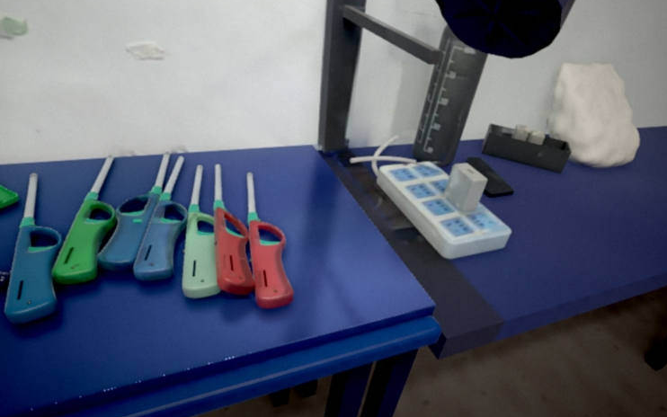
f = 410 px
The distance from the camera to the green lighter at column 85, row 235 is 45.9 centimeters.
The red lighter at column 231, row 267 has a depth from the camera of 42.6 centimeters.
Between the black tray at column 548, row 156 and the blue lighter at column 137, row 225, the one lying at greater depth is the black tray.
